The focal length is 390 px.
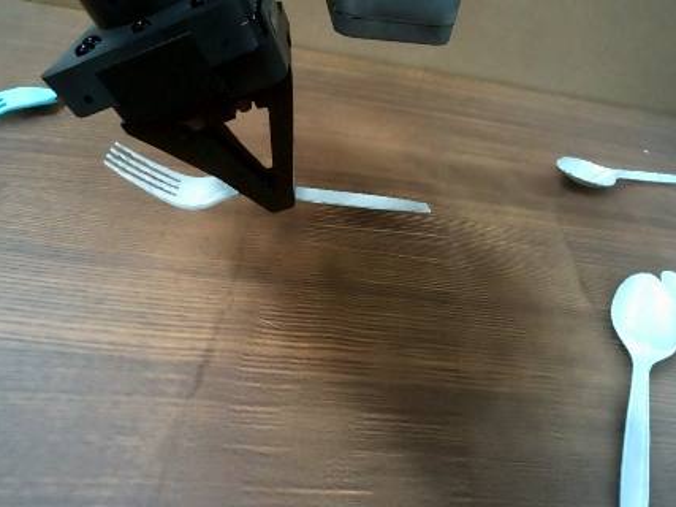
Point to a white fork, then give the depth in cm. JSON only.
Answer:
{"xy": [200, 192], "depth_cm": 20.3}

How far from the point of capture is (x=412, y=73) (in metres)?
0.45

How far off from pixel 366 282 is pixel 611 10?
0.42 meters

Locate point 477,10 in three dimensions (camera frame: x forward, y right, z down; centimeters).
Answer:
(40.9, 14.7, -25.6)

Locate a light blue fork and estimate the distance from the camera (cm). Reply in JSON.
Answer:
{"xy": [8, 102], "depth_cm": 27.8}

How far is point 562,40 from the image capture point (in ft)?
1.40

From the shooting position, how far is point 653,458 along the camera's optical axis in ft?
0.59

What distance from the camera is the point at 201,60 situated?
112 mm

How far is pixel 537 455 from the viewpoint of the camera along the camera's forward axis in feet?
0.57

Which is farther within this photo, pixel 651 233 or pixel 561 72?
pixel 561 72

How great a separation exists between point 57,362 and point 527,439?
21.3 cm

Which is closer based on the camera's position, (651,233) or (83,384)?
(83,384)

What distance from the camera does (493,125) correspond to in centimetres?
38.6

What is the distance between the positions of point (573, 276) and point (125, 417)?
10.46 inches

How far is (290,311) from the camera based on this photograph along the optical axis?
208 mm

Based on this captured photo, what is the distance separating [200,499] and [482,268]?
0.19m

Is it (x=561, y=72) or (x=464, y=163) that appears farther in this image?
(x=561, y=72)

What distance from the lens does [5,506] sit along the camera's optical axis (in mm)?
138

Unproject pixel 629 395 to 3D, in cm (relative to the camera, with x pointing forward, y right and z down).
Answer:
(20.1, 15.3, 7.4)
